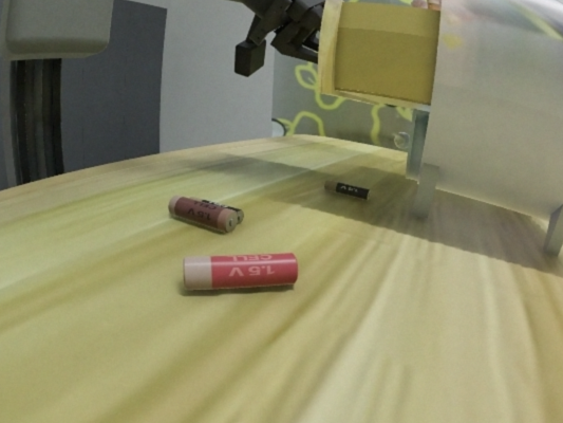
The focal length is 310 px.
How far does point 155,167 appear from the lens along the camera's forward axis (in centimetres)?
33.8

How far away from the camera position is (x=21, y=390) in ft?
0.201

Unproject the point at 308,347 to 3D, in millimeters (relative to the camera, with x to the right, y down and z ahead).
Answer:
(10, 48, 103)

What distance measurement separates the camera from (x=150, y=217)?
0.658 feet

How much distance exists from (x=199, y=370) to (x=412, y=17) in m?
0.239

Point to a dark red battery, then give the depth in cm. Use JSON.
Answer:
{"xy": [182, 209], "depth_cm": 19.6}

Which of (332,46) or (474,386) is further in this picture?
(332,46)

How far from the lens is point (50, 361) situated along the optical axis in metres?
0.076

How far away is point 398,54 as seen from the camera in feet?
0.619

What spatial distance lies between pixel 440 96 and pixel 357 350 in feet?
0.564

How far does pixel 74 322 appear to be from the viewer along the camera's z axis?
0.097 m

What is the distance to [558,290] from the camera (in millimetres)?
141

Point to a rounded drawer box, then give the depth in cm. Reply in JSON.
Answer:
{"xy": [514, 47], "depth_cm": 14.4}

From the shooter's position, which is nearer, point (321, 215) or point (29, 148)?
point (321, 215)

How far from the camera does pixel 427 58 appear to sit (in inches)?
7.10

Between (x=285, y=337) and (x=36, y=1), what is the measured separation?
0.471m

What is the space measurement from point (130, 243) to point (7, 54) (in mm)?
377

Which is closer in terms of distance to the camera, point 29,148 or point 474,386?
point 474,386

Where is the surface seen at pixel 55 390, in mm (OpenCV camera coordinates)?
(-70, 54, 66)
